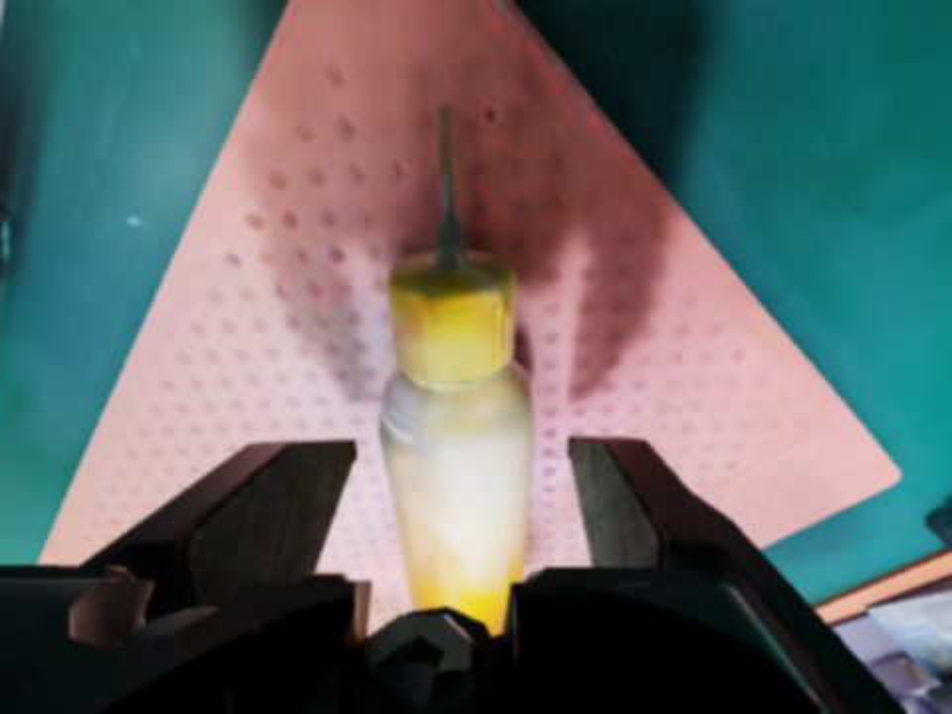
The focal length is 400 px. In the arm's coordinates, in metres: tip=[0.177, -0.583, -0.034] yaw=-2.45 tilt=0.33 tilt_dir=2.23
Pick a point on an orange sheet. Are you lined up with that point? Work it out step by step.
Orange sheet: pixel (949, 566)
Where the gripper would land: (470, 402)
Offset right in the image: about 0.169 m
Offset up in the image: about -0.073 m
Image right, in the arm's axes = (cos(yaw), sin(yaw)) = (cos(-2.45), sin(-2.45)) = (-0.770, -0.638)
Image up, in the arm's axes = (-sin(yaw), cos(yaw)) = (0.638, -0.770)
Move = offset right * image right + offset up * image up = 0.169 * (-0.770, -0.638) + (-0.073) * (0.638, -0.770) = (-0.177, -0.052) m
Target = tip + move = (0.177, -0.583) + (-0.177, -0.052) = (0.000, -0.635) m
Distance to move = sqrt((-0.177)^2 + (-0.052)^2) = 0.184 m
Lined up (within 0.02 m)? 0.184 >= 0.02, so no
